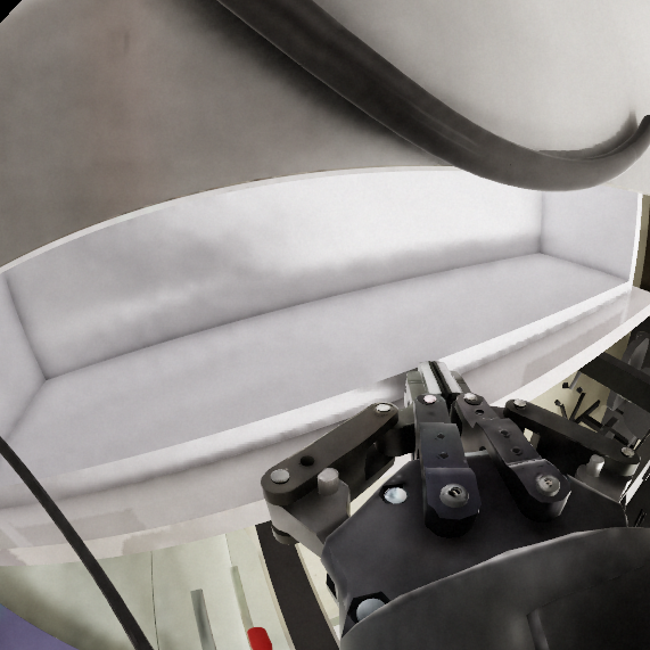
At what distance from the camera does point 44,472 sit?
0.112 m

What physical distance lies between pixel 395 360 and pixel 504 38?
0.497 ft

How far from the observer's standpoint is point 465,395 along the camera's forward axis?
0.376 feet

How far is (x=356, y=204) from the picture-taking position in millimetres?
255

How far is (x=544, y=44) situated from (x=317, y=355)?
0.176m

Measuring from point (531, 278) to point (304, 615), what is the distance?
1.664 feet

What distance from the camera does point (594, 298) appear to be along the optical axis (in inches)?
8.34

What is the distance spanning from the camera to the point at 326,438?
0.319ft

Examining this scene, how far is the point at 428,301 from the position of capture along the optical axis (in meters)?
0.241

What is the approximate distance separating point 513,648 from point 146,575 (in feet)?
1.807

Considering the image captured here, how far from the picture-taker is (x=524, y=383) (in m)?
0.157

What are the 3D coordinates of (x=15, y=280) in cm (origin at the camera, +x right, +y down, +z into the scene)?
(-24.8, -3.9, 17.6)

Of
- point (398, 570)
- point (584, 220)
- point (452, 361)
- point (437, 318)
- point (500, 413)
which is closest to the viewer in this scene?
point (398, 570)

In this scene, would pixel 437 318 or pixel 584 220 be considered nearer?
pixel 437 318

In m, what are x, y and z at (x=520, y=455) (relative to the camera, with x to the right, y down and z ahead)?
(0.053, 0.036, 0.073)

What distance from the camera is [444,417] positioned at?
0.342ft

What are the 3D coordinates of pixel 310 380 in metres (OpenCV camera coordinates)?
(-0.008, 0.028, 0.164)

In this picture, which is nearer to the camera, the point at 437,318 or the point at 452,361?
the point at 452,361

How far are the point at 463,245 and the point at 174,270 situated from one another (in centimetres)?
26.9

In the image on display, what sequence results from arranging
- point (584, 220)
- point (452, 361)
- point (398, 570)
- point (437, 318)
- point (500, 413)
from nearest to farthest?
point (398, 570) → point (500, 413) → point (452, 361) → point (437, 318) → point (584, 220)

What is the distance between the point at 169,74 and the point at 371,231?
0.815 ft

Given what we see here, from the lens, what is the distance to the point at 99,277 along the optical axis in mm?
205

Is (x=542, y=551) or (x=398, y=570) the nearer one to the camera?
(x=542, y=551)
